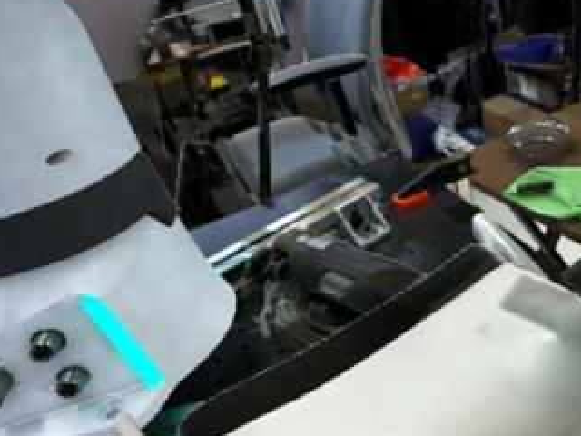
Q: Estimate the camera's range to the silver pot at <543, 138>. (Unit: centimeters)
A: 77.8 centimeters.
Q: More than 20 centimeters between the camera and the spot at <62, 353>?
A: Yes.
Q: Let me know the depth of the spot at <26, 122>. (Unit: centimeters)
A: 29.7 centimeters.
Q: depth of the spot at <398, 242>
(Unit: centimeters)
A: 52.4 centimeters.
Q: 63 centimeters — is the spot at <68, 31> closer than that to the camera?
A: Yes.
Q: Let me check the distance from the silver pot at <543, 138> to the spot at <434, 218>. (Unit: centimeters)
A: 37.6 centimeters.
